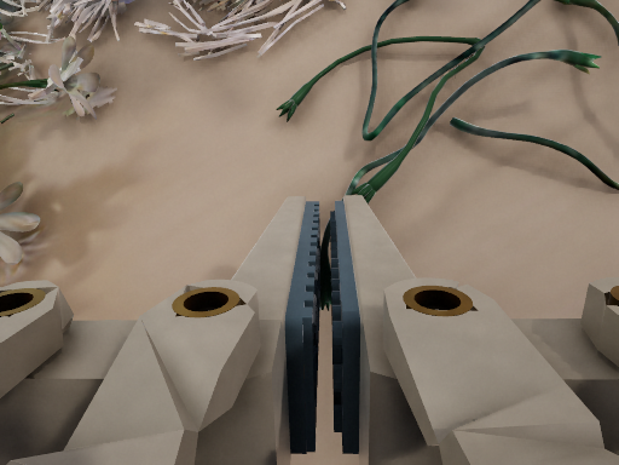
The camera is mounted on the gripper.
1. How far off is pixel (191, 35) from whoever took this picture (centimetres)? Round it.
17 cm from the camera.
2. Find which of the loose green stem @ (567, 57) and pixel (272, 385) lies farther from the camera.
The loose green stem @ (567, 57) is the farther one.
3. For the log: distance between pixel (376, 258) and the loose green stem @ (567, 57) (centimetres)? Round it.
9 cm
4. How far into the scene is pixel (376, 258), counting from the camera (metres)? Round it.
Depth: 0.06 m.
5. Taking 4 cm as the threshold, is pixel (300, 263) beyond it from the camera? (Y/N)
Y
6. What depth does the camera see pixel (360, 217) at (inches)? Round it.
About 3 in.
